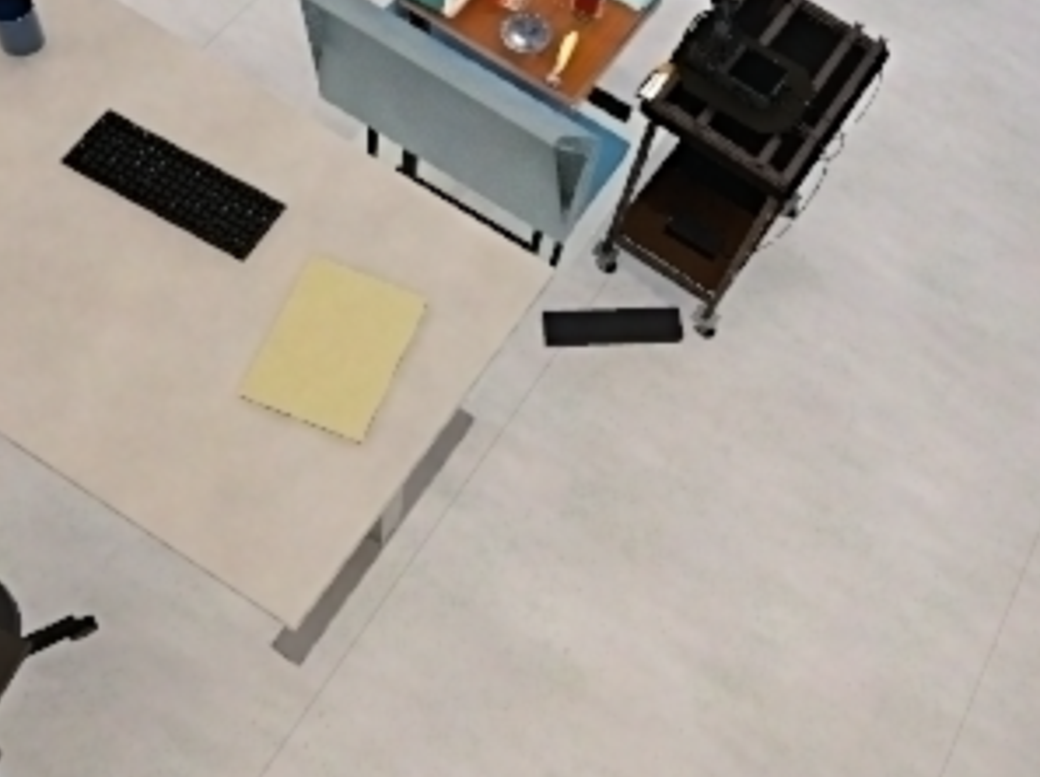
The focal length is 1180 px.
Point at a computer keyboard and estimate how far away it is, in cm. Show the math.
Pixel: (148, 162)
Opposite edges: (84, 135), (265, 234)
Size in the image = sqrt((265 - 84)^2 + (234 - 135)^2) = 206 px
Real size: about 35.6 cm
Distance = focal length * real size / size in the image = 1180 * 35.6 / 206 = 203.9 cm
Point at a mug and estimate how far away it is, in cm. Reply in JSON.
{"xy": [8, 5], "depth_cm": 205.6}
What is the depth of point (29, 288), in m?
1.888
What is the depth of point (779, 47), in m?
2.485
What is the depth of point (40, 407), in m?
1.806
